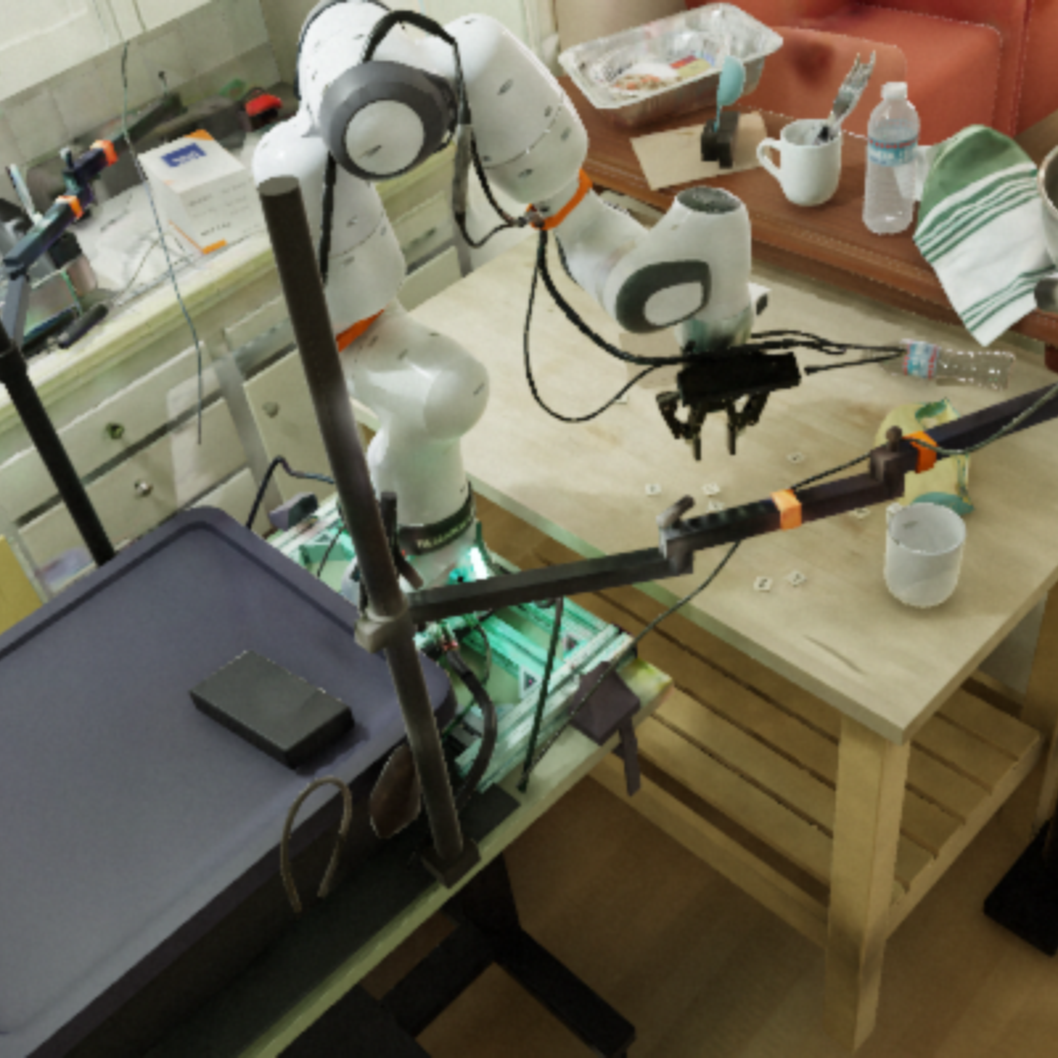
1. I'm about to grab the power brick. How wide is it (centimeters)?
Approx. 8cm.
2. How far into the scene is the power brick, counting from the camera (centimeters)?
Approx. 128cm.
